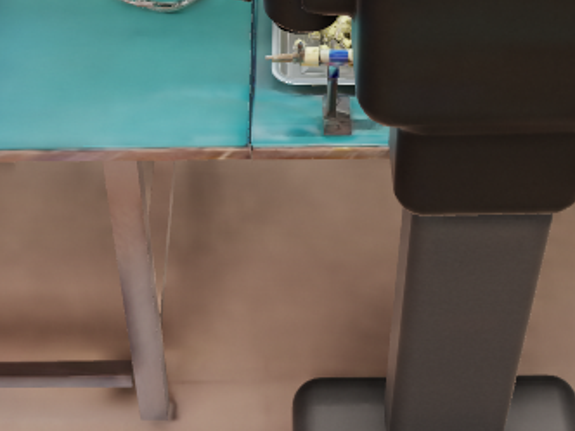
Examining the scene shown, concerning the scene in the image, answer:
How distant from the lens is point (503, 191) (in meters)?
1.523

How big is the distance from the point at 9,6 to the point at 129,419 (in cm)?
79.6

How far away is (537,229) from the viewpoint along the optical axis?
158.6cm

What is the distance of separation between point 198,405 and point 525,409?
634 millimetres

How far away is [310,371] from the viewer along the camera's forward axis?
2.422 metres

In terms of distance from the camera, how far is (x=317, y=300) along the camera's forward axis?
8.324 ft

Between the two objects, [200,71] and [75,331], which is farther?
[75,331]

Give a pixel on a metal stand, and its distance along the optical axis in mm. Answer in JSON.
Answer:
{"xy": [340, 116], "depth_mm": 1840}

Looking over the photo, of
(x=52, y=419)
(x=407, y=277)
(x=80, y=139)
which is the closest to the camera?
(x=407, y=277)

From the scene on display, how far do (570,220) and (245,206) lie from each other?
0.689 meters

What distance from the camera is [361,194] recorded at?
2730 mm

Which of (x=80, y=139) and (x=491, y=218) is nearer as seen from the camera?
(x=491, y=218)

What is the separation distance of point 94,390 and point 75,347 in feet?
0.364

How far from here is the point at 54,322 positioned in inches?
98.50

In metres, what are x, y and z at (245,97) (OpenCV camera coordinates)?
(-0.062, -0.173, 1.874)

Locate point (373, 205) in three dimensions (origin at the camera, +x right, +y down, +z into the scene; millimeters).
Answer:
(183, -22, 2710)

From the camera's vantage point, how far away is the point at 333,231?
266.1 cm

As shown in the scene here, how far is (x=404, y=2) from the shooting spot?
130.9cm
